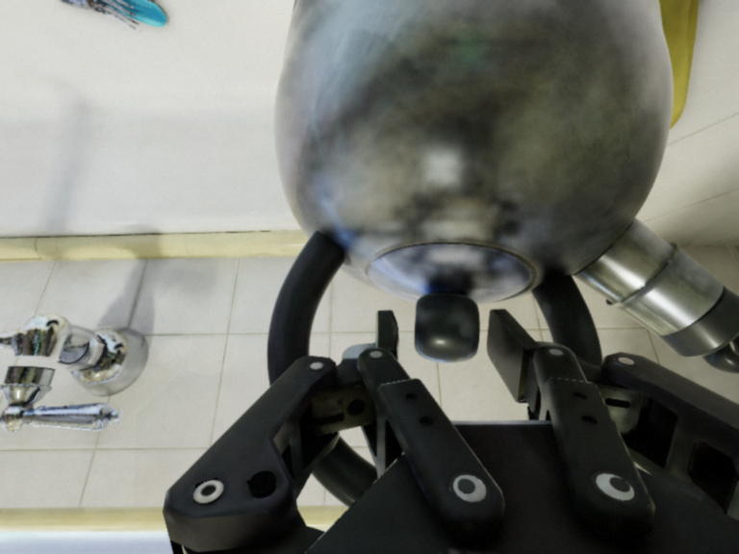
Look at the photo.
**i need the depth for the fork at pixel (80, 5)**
About 34.7 centimetres from the camera.

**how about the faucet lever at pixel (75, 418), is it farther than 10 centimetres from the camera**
yes

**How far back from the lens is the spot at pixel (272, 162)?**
Approximately 44.0 centimetres.

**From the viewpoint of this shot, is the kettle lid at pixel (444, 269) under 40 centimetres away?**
yes

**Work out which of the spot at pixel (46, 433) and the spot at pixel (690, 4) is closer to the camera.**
The spot at pixel (690, 4) is the nearer one.

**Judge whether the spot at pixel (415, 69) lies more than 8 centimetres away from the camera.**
yes

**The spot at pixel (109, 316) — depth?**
Depth: 41.1 centimetres.

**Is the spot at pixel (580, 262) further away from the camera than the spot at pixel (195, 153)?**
no

